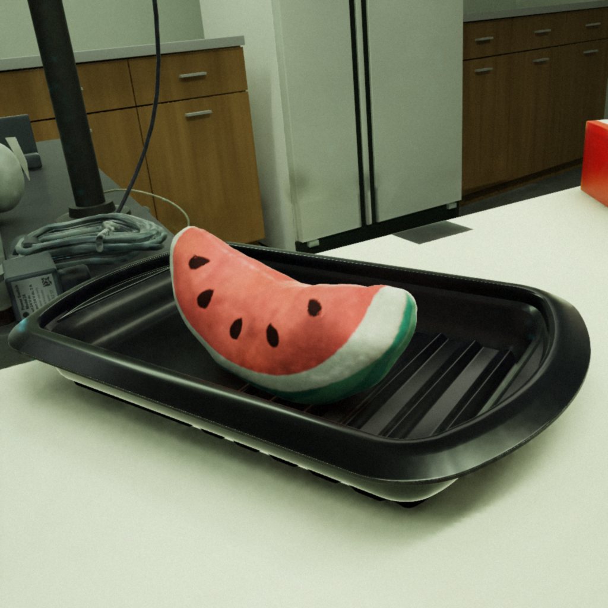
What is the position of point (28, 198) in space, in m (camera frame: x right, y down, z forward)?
(-0.399, -0.153, 0.921)

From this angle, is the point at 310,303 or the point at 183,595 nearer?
the point at 183,595

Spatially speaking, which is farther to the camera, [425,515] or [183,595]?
[425,515]

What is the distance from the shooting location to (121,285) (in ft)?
1.155

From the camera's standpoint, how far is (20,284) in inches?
18.96

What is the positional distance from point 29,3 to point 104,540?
650mm

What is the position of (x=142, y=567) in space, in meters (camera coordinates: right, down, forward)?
(-0.049, 0.081, 0.195)

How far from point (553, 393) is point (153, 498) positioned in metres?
0.141

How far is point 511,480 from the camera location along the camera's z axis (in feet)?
0.709

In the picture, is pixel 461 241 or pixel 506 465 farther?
pixel 461 241

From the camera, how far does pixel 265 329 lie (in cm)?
24.5

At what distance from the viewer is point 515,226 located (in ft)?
1.532

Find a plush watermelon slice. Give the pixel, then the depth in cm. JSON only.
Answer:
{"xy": [269, 339], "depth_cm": 24.4}

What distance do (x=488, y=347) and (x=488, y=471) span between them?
3.39 inches

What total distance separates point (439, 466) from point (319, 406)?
0.280ft

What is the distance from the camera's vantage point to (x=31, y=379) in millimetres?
315

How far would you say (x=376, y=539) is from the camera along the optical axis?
0.197m

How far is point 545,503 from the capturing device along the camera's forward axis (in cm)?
20.5
